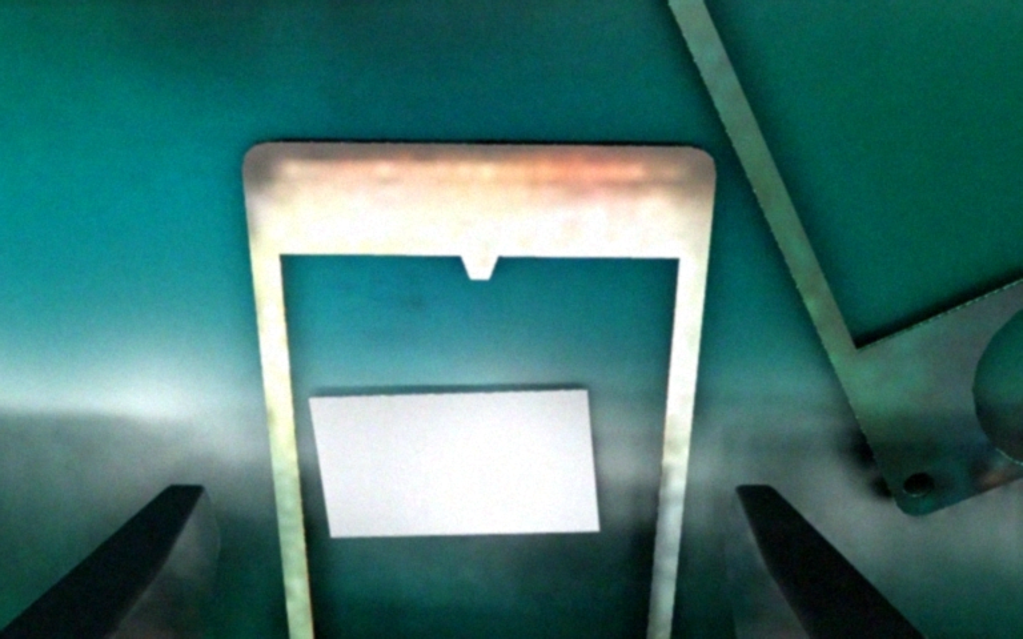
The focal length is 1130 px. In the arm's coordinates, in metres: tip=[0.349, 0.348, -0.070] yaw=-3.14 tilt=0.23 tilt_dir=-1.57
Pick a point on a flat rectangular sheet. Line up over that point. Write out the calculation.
Flat rectangular sheet: pixel (512, 465)
Spot straight below the gripper: (473, 457)
Error right in the image ≈ 0.004 m
Error up in the image ≈ -0.002 m
Image right, in the arm's axes = (cos(yaw), sin(yaw)) = (cos(-3.14), sin(-3.14)) = (-1.000, -0.002)
Image up, in the arm's axes = (-sin(yaw), cos(yaw)) = (0.002, -1.000)
Move = error right × image right + error up × image up = 0.004 × (-1.000, -0.002) + (-0.002) × (0.002, -1.000) = (-0.004, 0.002) m
Target = tip + move = (0.349, 0.348) + (-0.004, 0.002) = (0.345, 0.350) m
Length of the move = √((-0.004)² + 0.002²) = 0.004 m
Lined up before the move (within 0.02 m)? 0.004 < 0.02, so yes
